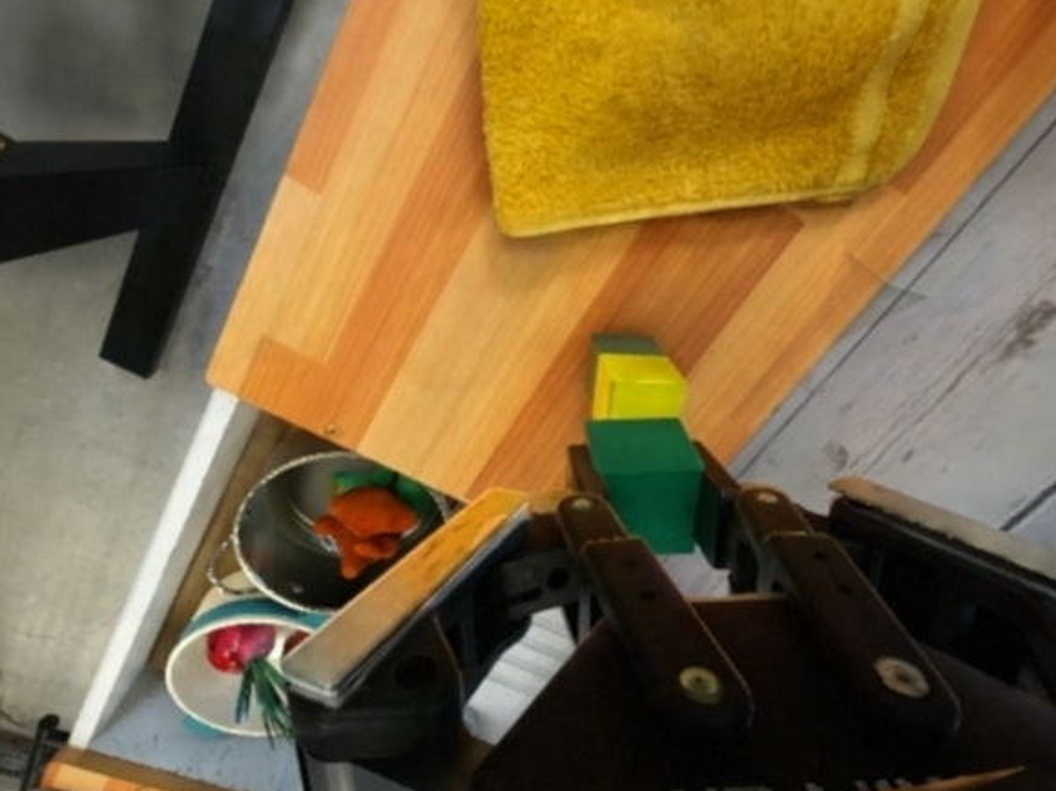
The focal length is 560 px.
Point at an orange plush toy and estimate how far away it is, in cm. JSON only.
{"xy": [362, 516], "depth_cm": 35.1}
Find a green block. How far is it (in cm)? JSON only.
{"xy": [621, 341], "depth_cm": 25.0}
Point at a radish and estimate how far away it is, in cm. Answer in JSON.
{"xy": [232, 644], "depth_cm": 39.4}
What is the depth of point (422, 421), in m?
0.28
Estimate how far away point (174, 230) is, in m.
0.73
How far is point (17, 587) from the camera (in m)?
1.03
